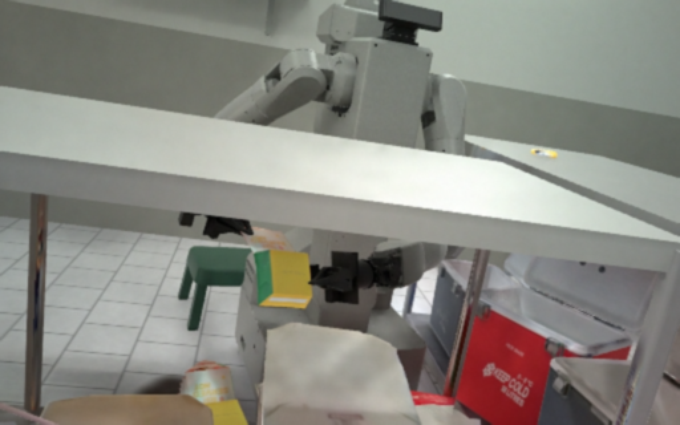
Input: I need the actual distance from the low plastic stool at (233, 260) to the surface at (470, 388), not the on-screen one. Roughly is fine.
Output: 1.1 m
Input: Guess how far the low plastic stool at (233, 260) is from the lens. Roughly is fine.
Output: 2.3 m
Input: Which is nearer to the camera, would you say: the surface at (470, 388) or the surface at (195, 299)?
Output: The surface at (470, 388)
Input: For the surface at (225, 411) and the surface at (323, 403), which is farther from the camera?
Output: The surface at (225, 411)
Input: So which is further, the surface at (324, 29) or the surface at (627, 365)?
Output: The surface at (324, 29)
